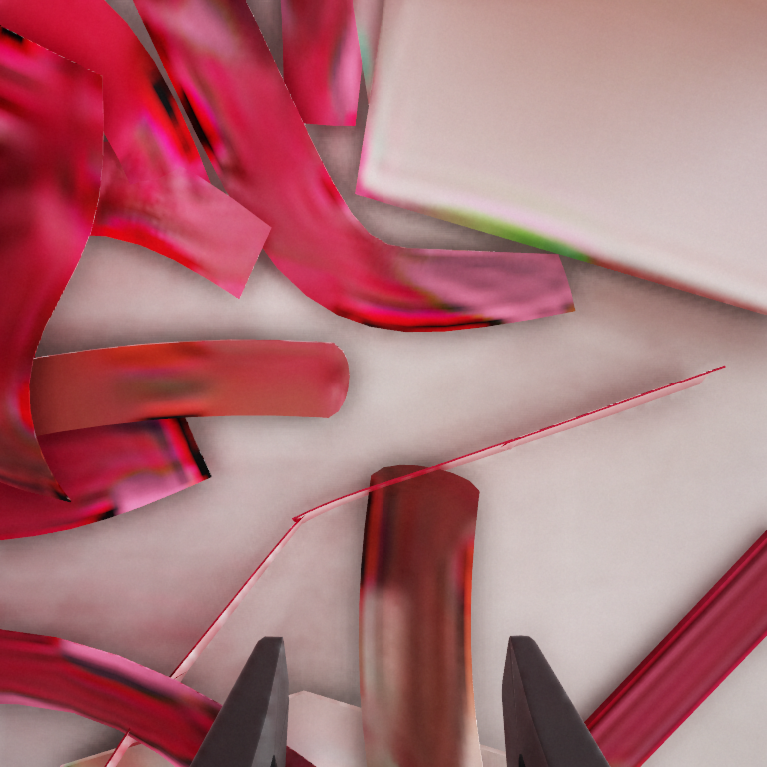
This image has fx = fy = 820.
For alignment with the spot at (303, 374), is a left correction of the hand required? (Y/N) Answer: Y
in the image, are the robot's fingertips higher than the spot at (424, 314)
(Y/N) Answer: N.
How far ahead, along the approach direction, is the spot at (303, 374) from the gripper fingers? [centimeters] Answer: I'd say 3.2 cm.
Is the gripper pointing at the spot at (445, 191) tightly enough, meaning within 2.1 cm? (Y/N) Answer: N
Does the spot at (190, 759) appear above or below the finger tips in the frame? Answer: In the frame, the spot at (190, 759) is below the finger tips.
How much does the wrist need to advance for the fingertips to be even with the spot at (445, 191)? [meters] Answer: Roughly 0.052 m.
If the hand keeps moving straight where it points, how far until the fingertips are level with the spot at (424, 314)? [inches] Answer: About 1.7 in.
